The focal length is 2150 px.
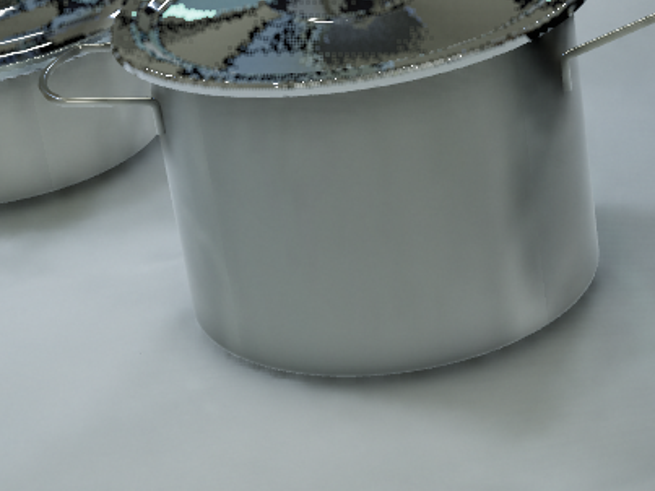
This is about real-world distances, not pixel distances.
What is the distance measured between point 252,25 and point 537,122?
6.1 cm

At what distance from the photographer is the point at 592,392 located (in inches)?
16.31

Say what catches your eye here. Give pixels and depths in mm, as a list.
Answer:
- taller small steel pot [348, 244]: 418 mm

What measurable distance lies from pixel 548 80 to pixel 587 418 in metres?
0.068

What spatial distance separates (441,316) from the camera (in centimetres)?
42.6

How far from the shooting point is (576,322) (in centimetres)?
44.1

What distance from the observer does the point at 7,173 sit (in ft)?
1.762

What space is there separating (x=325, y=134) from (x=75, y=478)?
0.082 m

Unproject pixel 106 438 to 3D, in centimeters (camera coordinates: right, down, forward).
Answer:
(-4.4, 3.8, 42.6)

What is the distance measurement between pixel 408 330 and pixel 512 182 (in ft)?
0.117

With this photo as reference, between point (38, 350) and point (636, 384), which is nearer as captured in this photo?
point (636, 384)

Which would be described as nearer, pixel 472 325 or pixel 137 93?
pixel 472 325

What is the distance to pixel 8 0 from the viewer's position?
0.552 metres

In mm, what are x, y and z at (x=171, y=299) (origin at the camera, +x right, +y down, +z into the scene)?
(-35, 12, 478)

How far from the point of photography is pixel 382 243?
0.418 m

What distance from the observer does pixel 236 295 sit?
437 millimetres

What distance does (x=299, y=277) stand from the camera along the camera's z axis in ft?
1.393

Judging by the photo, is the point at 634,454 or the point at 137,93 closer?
the point at 634,454
